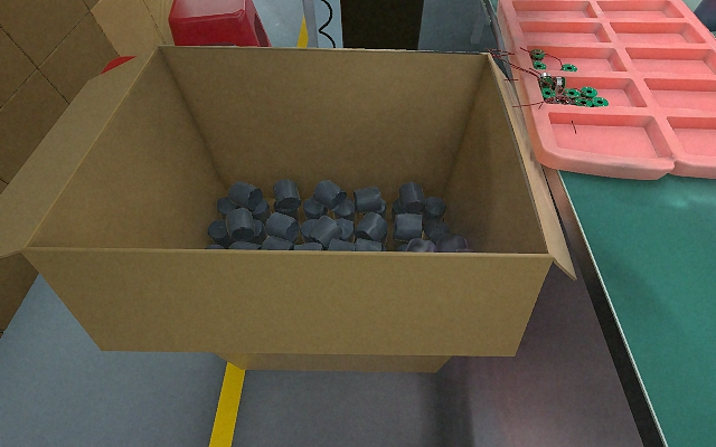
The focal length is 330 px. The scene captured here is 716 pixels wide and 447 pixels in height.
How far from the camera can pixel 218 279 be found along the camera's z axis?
1.226 feet

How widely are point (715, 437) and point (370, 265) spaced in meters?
0.322

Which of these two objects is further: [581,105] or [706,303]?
[581,105]

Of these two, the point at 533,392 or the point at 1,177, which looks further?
the point at 1,177

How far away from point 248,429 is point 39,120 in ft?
4.037

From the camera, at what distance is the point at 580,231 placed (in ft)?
1.295

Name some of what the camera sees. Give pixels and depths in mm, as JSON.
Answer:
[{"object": "cylindrical housing", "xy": [375, 221], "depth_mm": 695}]

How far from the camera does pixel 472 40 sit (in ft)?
6.088

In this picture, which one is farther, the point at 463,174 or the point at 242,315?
the point at 463,174

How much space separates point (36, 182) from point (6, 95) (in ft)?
3.104

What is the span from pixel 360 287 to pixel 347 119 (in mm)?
396

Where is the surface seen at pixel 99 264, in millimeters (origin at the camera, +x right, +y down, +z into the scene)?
(-282, 44, 364)

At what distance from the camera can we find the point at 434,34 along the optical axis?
76.15 inches

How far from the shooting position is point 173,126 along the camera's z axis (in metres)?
0.626

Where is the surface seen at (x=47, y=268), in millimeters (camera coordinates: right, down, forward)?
(-344, 50, 371)

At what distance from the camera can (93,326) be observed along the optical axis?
0.425 m

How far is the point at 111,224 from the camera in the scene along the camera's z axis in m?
0.478

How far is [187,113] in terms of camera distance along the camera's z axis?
2.196 feet
